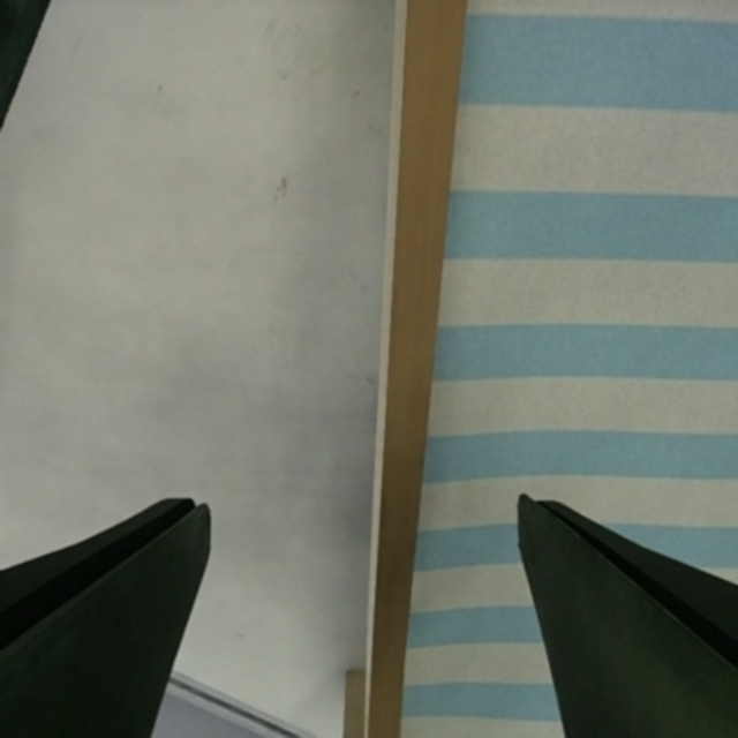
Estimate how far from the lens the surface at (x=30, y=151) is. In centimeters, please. 22.3 centimeters
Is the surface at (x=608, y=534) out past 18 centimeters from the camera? no
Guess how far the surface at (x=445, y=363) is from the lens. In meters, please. 0.154 meters
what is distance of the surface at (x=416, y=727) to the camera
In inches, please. 8.4 inches
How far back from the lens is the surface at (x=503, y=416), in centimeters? 16.6 centimeters
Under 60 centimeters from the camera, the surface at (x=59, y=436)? yes
